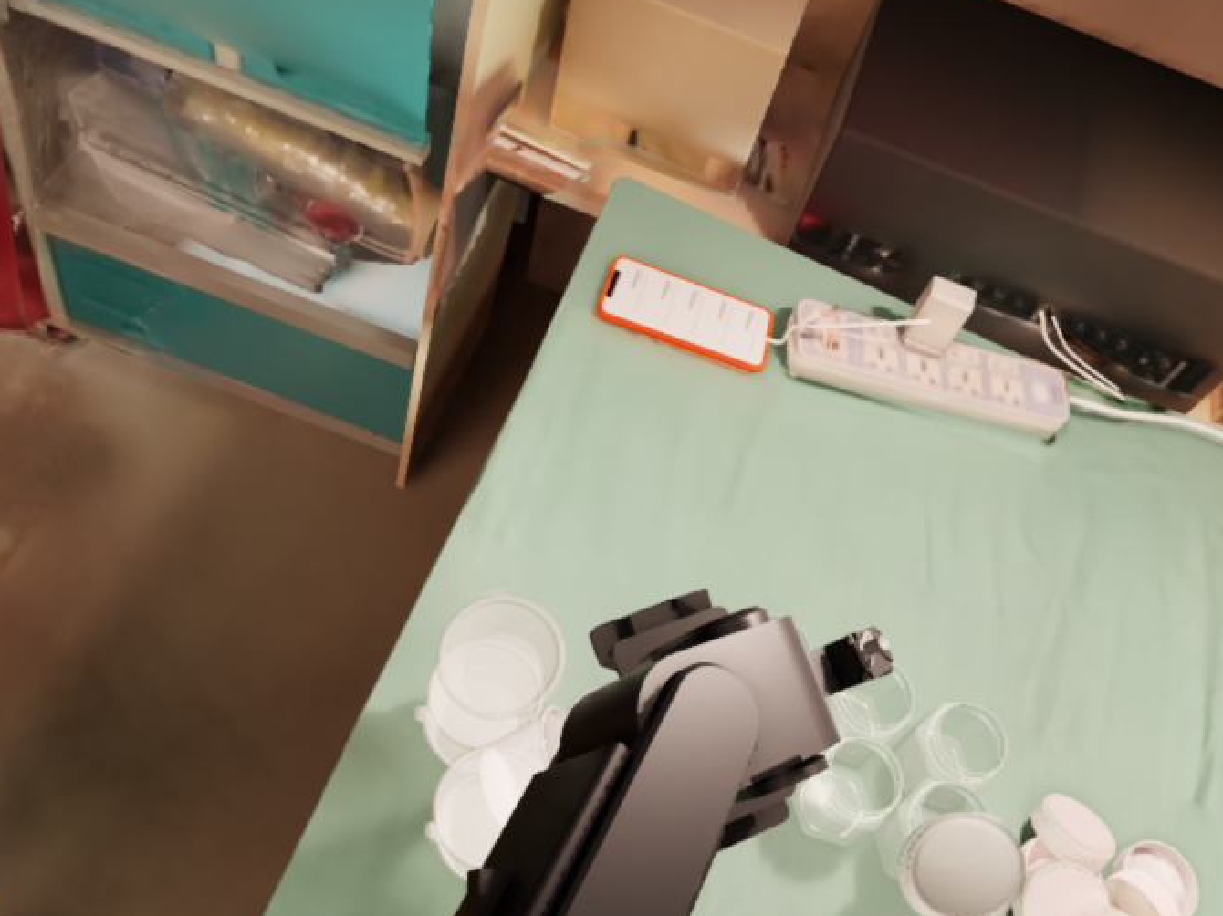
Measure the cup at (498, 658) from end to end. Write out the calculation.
Physical span ≈ 7.4 cm
Endpoints: (455, 702), (546, 611)
Span in the image = √((546 - 455)² + (702 - 611)²) = 129 px
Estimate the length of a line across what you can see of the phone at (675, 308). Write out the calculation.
Physical span ≈ 15.3 cm
Endpoints: (604, 284), (770, 342)
Span in the image = √((770 - 604)² + (342 - 284)²) = 176 px
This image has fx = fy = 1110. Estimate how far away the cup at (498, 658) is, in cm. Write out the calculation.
Depth = focal length · physical span / span in the image = 1110 · 7.4 / 129 = 63.7 cm
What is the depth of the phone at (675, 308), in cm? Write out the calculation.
Depth = focal length · physical span / span in the image = 1110 · 15.3 / 176 = 96.5 cm
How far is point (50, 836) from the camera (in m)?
1.173
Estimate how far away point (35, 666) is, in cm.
125.4
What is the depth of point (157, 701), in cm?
126.5
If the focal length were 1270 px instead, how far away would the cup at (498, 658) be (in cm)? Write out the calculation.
Depth = focal length · physical span / span in the image = 1270 · 7.4 / 129 = 72.9 cm
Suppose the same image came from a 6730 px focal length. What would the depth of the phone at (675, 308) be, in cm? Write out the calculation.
Depth = focal length · physical span / span in the image = 6730 · 15.3 / 176 = 585.1 cm
